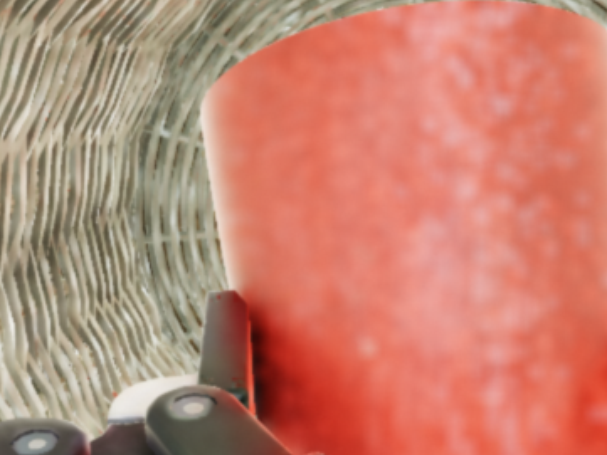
Which is nearest the camera out of the spot at pixel (x=64, y=175) and the spot at pixel (x=498, y=240)?
A. the spot at pixel (x=498, y=240)
B. the spot at pixel (x=64, y=175)
Answer:
A
Please report the distance between the lens and the spot at pixel (x=399, y=146).
A. 279 mm
B. 132 mm
C. 62 mm
Answer:
B
Let me know the depth of the spot at pixel (x=41, y=445).
A. 57 mm
B. 106 mm
Answer:
B
